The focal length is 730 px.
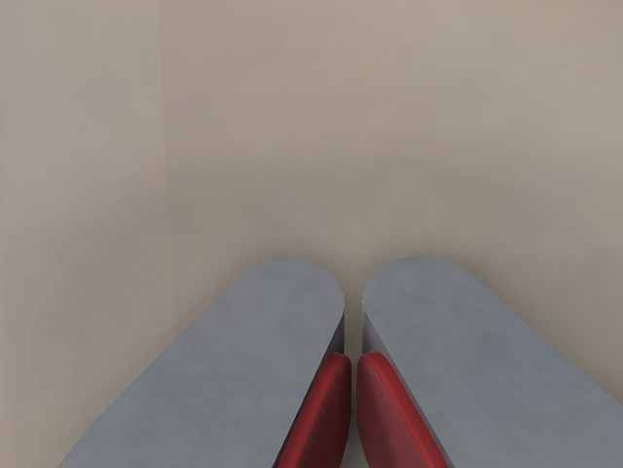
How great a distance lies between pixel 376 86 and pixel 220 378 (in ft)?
0.252

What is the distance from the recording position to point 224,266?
0.156 metres

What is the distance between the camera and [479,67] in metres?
0.156

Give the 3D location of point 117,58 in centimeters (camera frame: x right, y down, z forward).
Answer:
(-4.1, -3.7, 15.4)

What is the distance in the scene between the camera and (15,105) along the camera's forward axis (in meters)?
0.154

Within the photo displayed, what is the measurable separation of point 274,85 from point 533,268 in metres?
0.068

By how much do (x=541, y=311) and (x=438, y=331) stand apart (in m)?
0.056

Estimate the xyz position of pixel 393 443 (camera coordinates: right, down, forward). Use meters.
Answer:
(0.012, 0.031, 0.110)

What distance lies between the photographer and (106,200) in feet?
0.509

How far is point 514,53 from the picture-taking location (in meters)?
0.156

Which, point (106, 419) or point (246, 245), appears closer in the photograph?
point (106, 419)

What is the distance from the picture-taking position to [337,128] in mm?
156

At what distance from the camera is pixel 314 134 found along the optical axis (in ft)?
0.511

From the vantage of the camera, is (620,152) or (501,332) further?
(620,152)

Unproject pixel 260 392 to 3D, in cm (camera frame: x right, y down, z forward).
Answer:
(-0.7, 2.2, 10.4)

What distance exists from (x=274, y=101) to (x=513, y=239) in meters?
0.059

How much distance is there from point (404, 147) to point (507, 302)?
0.040 meters

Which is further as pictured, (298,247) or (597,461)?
(298,247)

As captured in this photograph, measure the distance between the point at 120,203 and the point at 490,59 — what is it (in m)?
0.084

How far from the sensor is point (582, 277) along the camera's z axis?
0.517 ft

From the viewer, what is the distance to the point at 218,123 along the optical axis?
155 millimetres
